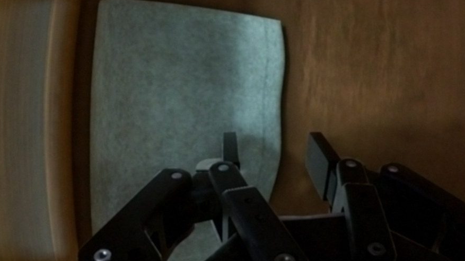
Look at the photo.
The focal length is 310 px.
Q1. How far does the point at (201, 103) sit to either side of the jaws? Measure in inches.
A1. 1.5 inches left

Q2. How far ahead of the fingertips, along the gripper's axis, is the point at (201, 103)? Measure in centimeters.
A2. Roughly 1.8 centimeters

